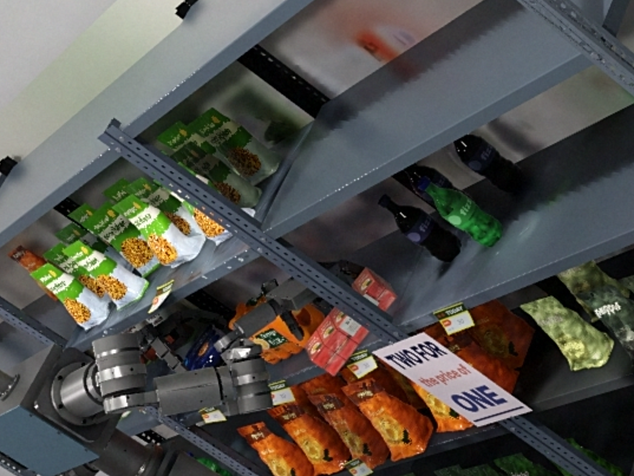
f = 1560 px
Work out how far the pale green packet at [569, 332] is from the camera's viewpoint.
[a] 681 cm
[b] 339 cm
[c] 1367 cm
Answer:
[b] 339 cm
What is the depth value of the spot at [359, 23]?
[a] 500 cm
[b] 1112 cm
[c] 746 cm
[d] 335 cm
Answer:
[d] 335 cm
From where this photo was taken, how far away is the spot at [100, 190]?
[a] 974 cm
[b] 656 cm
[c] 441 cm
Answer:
[c] 441 cm
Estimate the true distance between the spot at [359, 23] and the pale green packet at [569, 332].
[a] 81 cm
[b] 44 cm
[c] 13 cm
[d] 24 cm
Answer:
[a] 81 cm
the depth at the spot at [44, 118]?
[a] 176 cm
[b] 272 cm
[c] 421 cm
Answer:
[c] 421 cm
